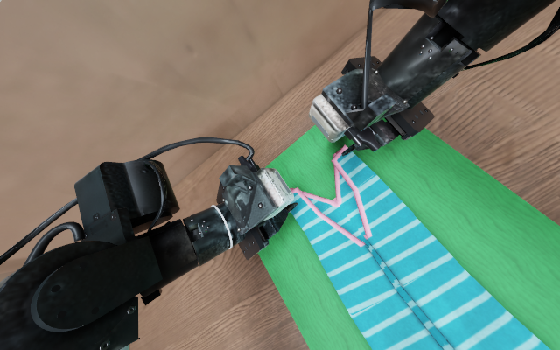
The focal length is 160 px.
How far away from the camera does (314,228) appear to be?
11.08 inches

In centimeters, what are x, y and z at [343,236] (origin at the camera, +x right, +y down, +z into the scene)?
(10.2, 9.9, 26.4)

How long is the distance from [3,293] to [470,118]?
55.3 cm

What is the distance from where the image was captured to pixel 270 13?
28.5 centimetres

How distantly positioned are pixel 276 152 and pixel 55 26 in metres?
0.364

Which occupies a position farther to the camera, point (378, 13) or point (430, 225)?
point (378, 13)

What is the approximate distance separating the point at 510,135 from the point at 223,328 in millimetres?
684

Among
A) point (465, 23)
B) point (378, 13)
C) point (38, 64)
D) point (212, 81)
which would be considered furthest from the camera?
point (378, 13)

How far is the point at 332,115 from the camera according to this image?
144 mm

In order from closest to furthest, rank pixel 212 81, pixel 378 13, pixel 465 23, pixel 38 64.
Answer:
1. pixel 465 23
2. pixel 38 64
3. pixel 212 81
4. pixel 378 13

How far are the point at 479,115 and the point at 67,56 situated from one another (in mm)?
646

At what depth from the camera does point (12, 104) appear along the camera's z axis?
22.1 cm

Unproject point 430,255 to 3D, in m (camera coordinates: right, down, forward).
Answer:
(0.204, 0.110, 0.223)

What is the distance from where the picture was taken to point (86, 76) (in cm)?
23.5

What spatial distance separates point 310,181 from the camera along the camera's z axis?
1.016ft

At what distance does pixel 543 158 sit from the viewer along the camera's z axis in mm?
262

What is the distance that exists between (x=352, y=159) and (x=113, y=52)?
0.388 metres

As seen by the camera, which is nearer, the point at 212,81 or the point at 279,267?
the point at 279,267

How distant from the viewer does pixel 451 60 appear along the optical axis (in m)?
0.127

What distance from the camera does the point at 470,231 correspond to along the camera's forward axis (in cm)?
22.1

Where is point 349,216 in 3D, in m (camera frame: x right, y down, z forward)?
(0.114, 0.068, 0.270)

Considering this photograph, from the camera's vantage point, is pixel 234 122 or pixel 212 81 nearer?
pixel 212 81

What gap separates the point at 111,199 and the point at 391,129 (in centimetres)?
27.8
